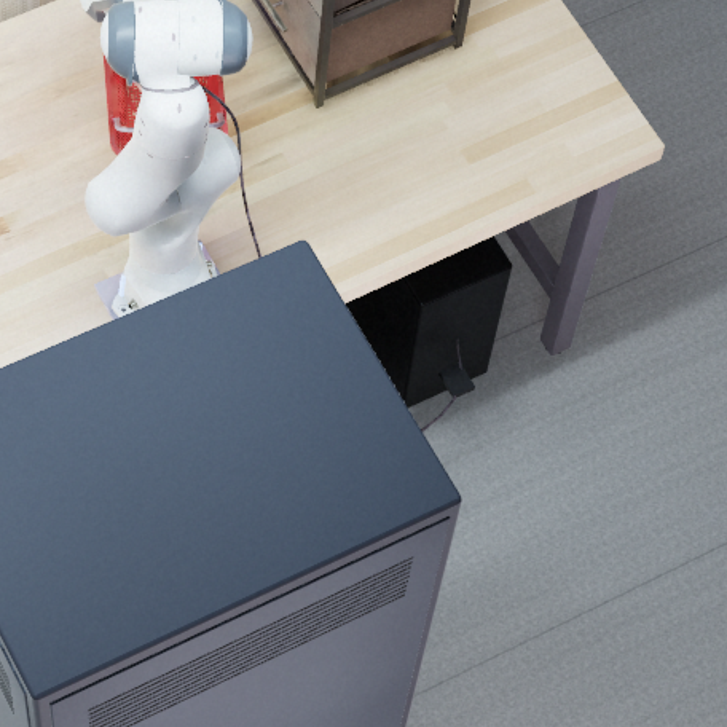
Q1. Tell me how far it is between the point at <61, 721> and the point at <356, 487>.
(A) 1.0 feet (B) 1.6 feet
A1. B

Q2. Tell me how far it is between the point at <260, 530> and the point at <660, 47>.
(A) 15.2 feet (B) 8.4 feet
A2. B

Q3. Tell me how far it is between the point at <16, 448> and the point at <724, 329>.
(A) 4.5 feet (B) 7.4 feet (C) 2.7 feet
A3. B

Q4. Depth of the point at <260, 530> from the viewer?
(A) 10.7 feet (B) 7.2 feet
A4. A

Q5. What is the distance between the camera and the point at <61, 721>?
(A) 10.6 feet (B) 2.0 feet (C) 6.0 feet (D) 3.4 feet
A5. A

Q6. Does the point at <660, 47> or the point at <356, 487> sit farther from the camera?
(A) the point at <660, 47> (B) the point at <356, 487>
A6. A

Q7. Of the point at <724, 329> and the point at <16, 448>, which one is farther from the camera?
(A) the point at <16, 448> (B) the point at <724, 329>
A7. B

